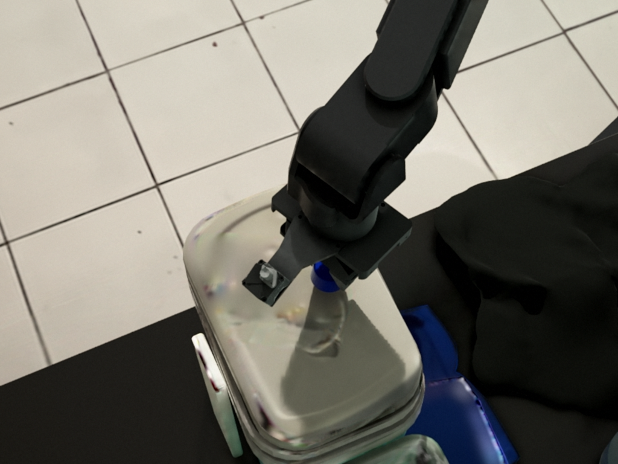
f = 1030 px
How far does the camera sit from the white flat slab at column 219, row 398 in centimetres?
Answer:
about 91.7 centimetres
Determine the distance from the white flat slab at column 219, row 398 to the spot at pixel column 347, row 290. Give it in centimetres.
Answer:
about 15.0 centimetres
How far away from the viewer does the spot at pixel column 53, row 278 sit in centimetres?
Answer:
about 196.4 centimetres
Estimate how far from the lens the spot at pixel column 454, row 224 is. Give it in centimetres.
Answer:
about 116.2 centimetres
